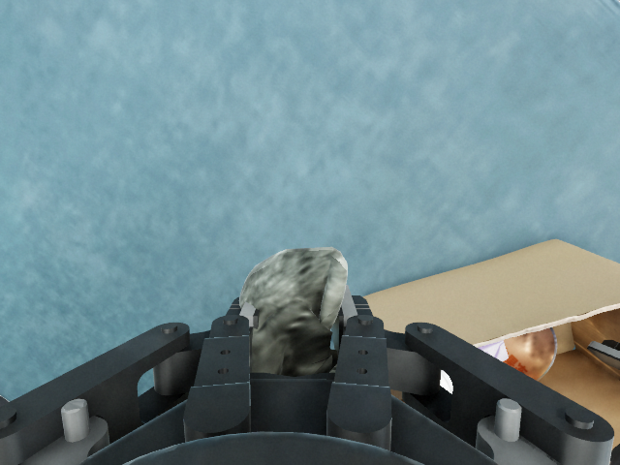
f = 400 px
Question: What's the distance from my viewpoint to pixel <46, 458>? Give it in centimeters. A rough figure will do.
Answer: Maybe 8 centimeters.

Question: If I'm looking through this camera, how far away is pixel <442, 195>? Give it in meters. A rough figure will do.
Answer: Pixel <442, 195> sits about 0.40 meters away.

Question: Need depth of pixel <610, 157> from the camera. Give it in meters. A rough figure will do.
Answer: It's roughly 0.39 meters from the lens.

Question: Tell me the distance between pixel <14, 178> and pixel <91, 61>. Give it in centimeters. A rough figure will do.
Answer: Straight line: 14 centimeters.

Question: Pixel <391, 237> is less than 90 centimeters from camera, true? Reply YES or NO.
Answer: YES.

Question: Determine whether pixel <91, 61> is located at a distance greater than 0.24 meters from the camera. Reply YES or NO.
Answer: YES.

